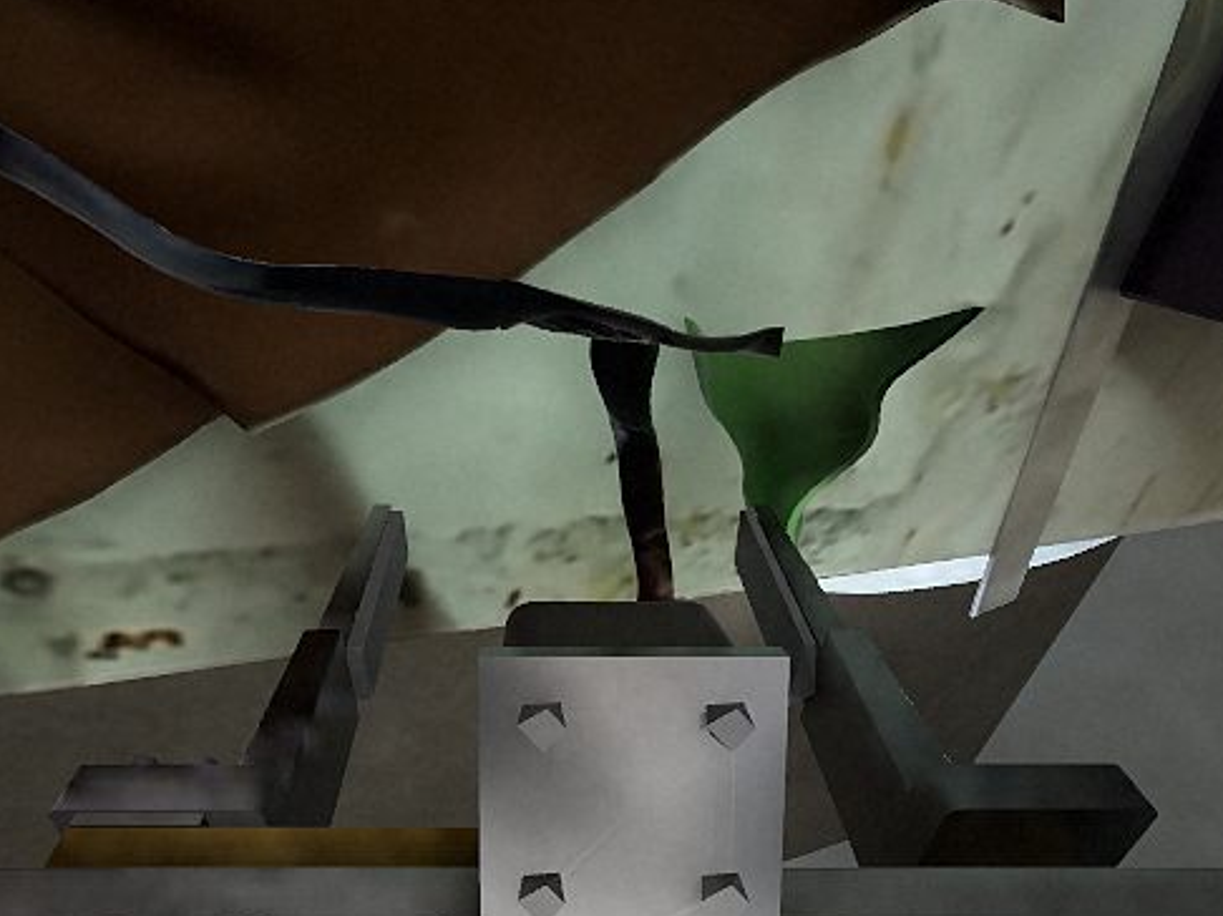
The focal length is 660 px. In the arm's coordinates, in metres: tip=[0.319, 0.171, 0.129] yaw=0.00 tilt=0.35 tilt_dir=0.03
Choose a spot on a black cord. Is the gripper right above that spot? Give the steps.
Black cord: at (637, 454)
Spot straight below the gripper: (503, 429)
Offset right in the image ~ 0.033 m
Offset up in the image ~ -0.001 m
Image right, in the arm's axes = (cos(yaw), sin(yaw)) = (cos(0.00), sin(0.00)) = (1.000, 0.000)
Image up, in the arm's axes = (-sin(yaw), cos(yaw)) = (0.000, 1.000)
Move = offset right * image right + offset up * image up = 0.033 * (1.000, 0.000) + (-0.001) * (0.000, 1.000) = (0.033, -0.001) m
Goal = tip + move = (0.319, 0.171) + (0.033, -0.001) = (0.352, 0.170) m
Distance to move = sqrt(0.033**2 + (-0.001)**2) = 0.033 m
Lined up (within 0.02 m)? 0.033 >= 0.02, so no
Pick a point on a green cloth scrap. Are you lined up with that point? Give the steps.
Green cloth scrap: at (831, 388)
Spot straight below the gripper: (503, 429)
Offset right in the image ~ 0.064 m
Offset up in the image ~ 0.031 m
Image right, in the arm's axes = (cos(yaw), sin(yaw)) = (cos(0.00), sin(0.00)) = (1.000, 0.000)
Image up, in the arm's axes = (-sin(yaw), cos(yaw)) = (0.000, 1.000)
Move = offset right * image right + offset up * image up = 0.064 * (1.000, 0.000) + 0.031 * (0.000, 1.000) = (0.064, 0.031) m
Goal = tip + move = (0.319, 0.171) + (0.064, 0.031) = (0.383, 0.202) m
Distance to move = sqrt(0.064**2 + 0.031**2) = 0.071 m
Lined up (within 0.02 m)? 0.071 >= 0.02, so no
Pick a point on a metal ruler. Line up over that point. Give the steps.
Metal ruler: at (1183, 71)
Spot straight below the gripper: (503, 429)
Offset right in the image ~ 0.252 m
Offset up in the image ~ 0.096 m
Image right, in the arm's axes = (cos(yaw), sin(yaw)) = (cos(0.00), sin(0.00)) = (1.000, 0.000)
Image up, in the arm's axes = (-sin(yaw), cos(yaw)) = (0.000, 1.000)
Move = offset right * image right + offset up * image up = 0.252 * (1.000, 0.000) + 0.096 * (0.000, 1.000) = (0.252, 0.096) m
Goal = tip + move = (0.319, 0.171) + (0.252, 0.096) = (0.571, 0.267) m
Distance to move = sqrt(0.252**2 + 0.096**2) = 0.270 m
Lined up before the move (within 0.02 m)? 0.270 >= 0.02, so no
